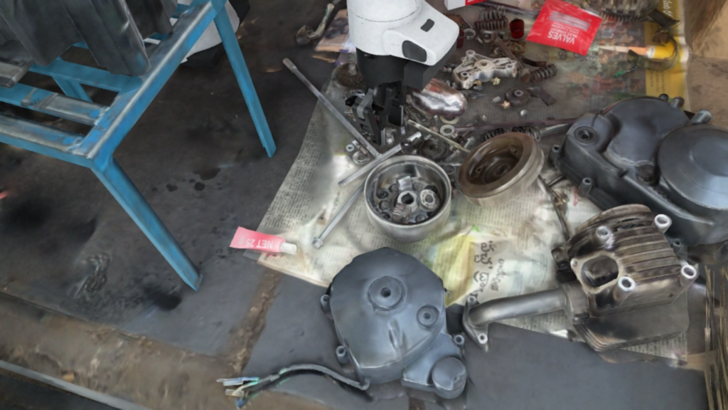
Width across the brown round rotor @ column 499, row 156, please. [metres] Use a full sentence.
In reality, the brown round rotor @ column 499, row 156 is 0.112 m wide.
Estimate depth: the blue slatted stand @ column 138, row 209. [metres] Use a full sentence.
The blue slatted stand @ column 138, row 209 has a depth from the camera of 0.538 m.
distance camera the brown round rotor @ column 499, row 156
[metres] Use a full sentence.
From the viewpoint of this photo, the brown round rotor @ column 499, row 156 is 0.725 m away.
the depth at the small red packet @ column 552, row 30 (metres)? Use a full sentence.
From where the picture was taken, the small red packet @ column 552, row 30 is about 0.886 m away.
